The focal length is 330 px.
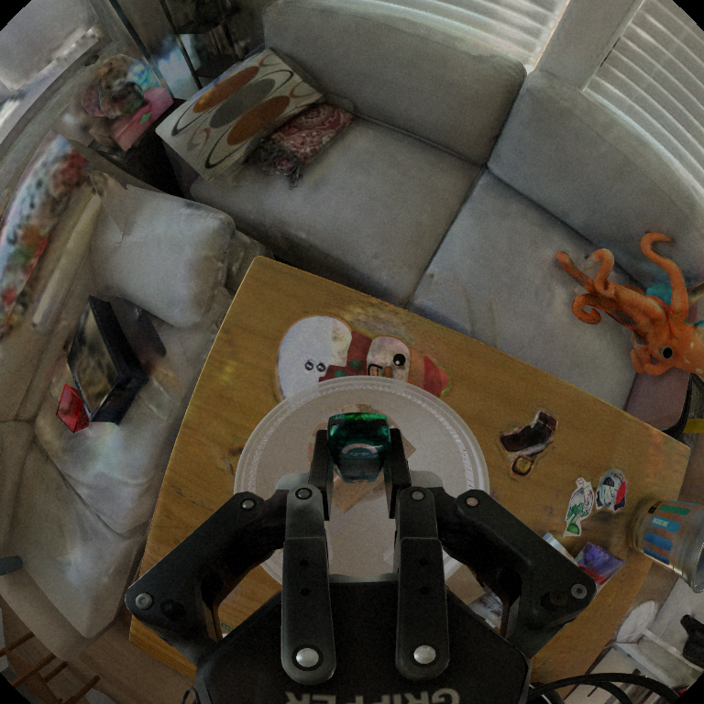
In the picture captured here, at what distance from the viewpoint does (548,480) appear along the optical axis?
10.41 inches

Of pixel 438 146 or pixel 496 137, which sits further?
pixel 438 146

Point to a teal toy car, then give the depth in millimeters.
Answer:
(349, 450), 125 millimeters

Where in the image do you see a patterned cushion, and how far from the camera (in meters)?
(225, 103), 0.727 meters

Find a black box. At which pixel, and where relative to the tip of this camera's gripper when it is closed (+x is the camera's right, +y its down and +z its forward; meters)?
(101, 333), offset (-0.754, -0.100, 0.634)

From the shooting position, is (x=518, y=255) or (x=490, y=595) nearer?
(x=490, y=595)

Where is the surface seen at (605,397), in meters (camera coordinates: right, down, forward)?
(0.840, 0.150, 0.854)

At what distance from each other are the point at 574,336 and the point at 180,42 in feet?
6.37

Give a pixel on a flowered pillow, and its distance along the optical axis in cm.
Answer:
(60, 159), 57.1 cm

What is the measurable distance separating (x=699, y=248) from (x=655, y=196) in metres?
0.24

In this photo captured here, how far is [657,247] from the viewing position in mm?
677

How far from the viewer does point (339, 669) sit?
0.05 metres

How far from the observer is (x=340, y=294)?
11.45 inches

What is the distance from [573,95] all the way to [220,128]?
99.2 cm

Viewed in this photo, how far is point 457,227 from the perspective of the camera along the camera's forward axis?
912 mm

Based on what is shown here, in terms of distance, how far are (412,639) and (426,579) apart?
0.058 ft

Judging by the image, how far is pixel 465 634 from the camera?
0.184ft

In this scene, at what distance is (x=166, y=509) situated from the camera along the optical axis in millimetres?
260

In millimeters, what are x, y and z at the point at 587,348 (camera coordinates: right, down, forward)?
(750, -10, 861)

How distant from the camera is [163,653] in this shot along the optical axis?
22.9 cm

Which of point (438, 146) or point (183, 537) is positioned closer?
point (183, 537)
